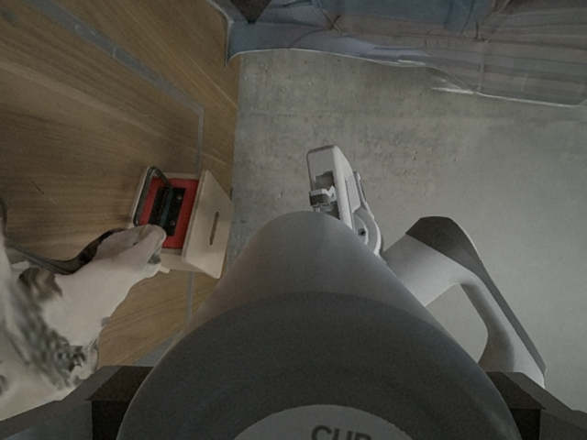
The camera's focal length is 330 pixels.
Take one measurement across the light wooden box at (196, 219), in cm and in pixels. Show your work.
Real size ≈ 17.0 cm
Edge pixels: (195, 271), (198, 174)
Size in the image = √((198 - 195)² + (271 - 174)²) = 97 px
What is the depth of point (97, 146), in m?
0.44
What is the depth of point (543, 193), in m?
0.86
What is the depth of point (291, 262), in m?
0.08
